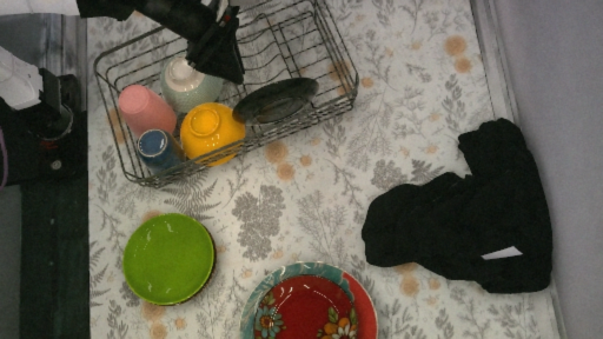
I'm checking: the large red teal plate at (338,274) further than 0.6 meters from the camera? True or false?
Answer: True
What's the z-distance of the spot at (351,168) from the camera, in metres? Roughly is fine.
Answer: 1.4 meters
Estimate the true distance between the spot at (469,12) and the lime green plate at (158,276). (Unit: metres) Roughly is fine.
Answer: 0.7 meters
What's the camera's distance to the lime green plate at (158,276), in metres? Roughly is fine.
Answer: 1.4 meters
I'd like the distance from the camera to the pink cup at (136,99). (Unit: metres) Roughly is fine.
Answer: 1.3 meters
